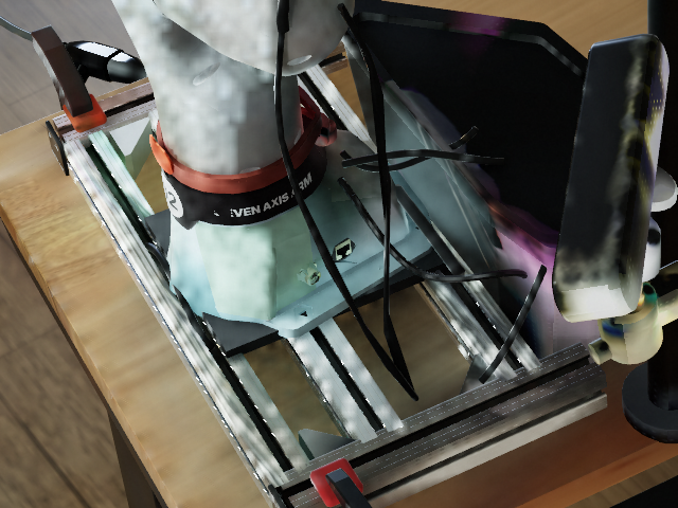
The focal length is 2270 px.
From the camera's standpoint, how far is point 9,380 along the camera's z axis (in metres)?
2.846

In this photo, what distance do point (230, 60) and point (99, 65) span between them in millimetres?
481

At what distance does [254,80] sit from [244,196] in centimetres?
10.0

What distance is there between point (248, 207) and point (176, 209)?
67mm

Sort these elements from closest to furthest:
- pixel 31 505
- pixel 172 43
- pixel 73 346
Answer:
pixel 172 43
pixel 73 346
pixel 31 505

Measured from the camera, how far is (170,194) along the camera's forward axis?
179.2 cm

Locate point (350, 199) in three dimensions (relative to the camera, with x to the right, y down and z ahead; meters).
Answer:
(0.009, -0.044, 1.825)

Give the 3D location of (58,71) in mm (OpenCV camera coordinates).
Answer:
(-249, -162, 2016)

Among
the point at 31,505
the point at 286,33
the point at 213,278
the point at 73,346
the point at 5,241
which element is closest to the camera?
the point at 286,33

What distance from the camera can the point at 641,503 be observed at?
2.501m

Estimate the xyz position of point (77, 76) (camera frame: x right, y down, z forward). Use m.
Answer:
(-0.231, -0.157, 2.014)

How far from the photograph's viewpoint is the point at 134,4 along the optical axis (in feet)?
5.474

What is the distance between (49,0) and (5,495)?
2.977 ft

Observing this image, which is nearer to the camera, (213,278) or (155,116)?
(213,278)

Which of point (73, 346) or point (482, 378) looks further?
point (73, 346)

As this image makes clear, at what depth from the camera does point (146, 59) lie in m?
1.700

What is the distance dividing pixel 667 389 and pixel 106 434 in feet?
3.782

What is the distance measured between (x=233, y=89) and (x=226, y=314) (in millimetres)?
226

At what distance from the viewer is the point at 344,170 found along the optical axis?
6.010ft

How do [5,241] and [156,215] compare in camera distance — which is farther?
[5,241]

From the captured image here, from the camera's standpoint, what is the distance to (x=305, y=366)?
72.72 inches

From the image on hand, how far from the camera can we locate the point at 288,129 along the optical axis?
1742 millimetres

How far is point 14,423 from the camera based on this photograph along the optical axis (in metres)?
2.798
